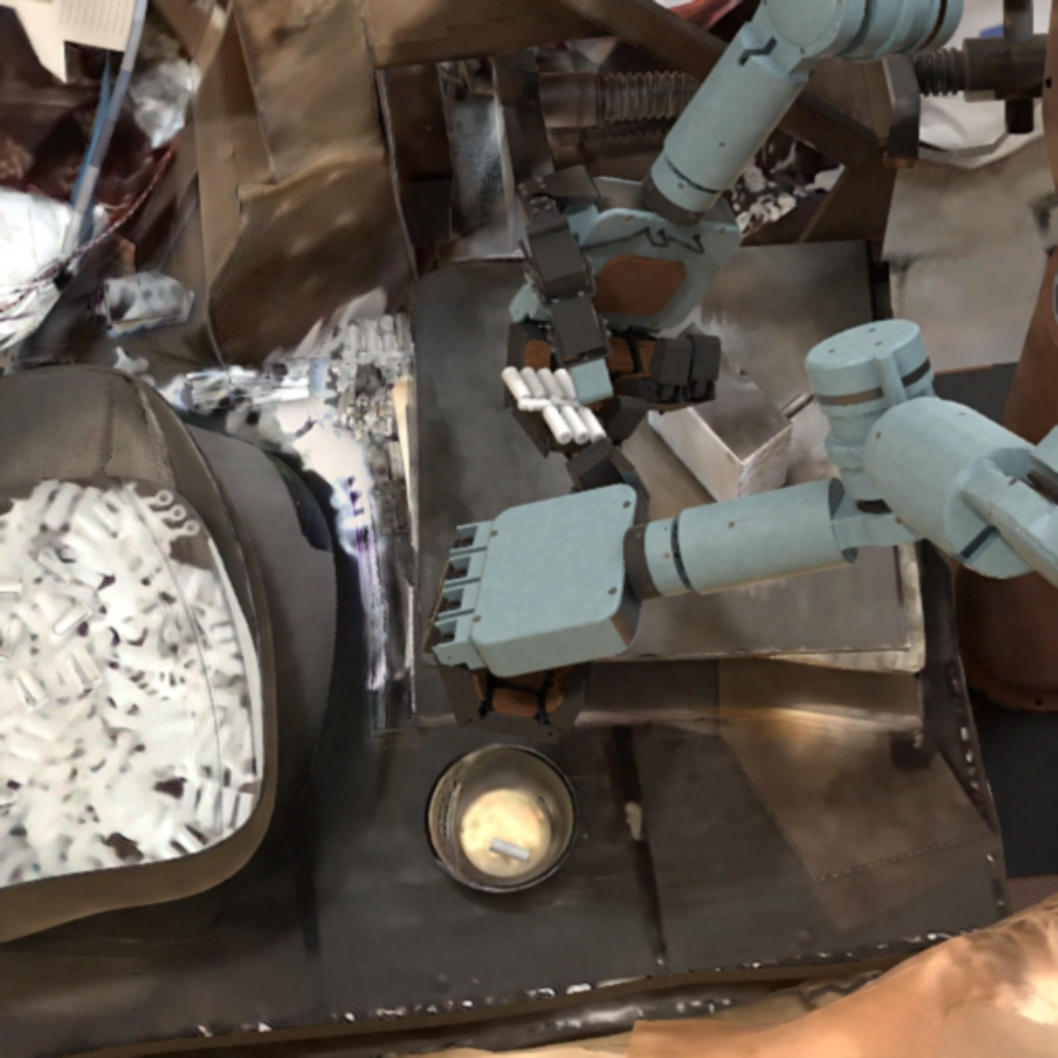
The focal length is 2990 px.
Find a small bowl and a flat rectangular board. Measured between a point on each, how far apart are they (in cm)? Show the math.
Small bowl: at (473, 817), depth: about 199.6 cm
Flat rectangular board: at (858, 660), depth: about 194.4 cm
Gap across the image: about 27.4 cm
Depth gap = 199.6 - 194.4 = 5.2 cm
Straight-line distance = sqrt(gap across the image^2 + depth gap^2) = sqrt(27.4^2 + 5.2^2) = 27.9 cm
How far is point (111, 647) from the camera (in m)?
2.010
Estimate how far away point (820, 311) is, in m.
2.031
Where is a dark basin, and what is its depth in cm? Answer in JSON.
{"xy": [65, 435], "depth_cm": 201.0}
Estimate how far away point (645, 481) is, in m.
1.985
